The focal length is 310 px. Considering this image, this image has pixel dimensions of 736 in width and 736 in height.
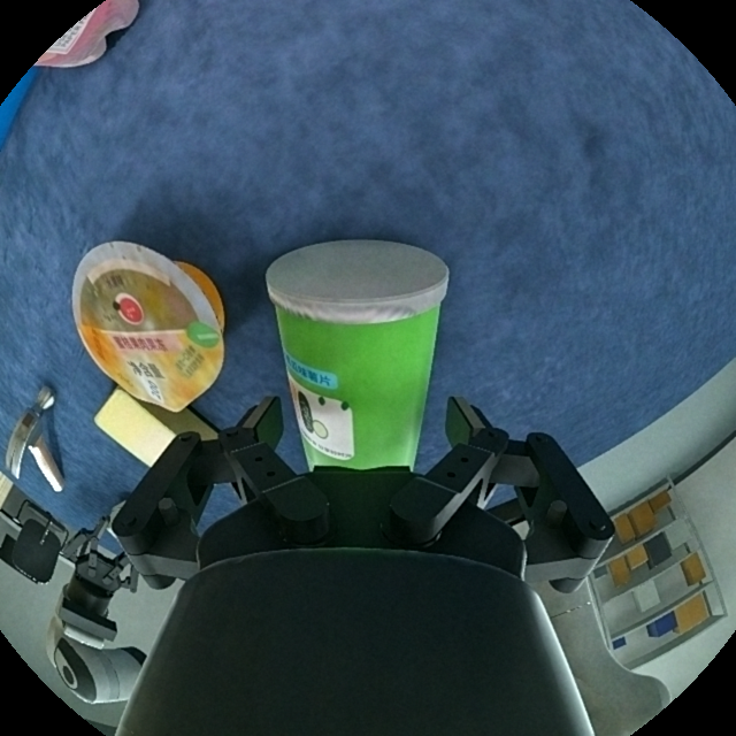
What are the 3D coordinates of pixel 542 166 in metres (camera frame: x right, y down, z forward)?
(0.087, -0.101, 0.116)

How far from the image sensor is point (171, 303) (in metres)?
0.119

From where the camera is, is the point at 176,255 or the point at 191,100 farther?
the point at 176,255

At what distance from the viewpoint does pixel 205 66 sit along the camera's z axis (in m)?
0.081

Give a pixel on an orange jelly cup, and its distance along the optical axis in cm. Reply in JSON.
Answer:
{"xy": [177, 345], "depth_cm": 13.3}

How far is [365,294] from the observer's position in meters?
0.090

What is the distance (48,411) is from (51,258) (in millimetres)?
215

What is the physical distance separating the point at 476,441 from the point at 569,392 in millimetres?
160

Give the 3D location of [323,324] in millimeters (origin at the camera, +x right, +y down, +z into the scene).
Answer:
(-14, -14, 96)

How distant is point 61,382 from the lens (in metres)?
0.195

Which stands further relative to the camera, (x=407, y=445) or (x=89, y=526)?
(x=89, y=526)

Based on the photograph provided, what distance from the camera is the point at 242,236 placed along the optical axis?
139 millimetres

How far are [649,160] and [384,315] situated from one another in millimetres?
196

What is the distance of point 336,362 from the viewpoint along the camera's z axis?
0.105 m

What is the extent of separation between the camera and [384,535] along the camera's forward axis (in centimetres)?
6.6

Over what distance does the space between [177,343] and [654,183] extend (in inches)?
11.38

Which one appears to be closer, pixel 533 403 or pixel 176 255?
pixel 176 255

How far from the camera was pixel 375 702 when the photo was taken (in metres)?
0.015

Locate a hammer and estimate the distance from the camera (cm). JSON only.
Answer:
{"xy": [28, 427], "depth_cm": 16.2}
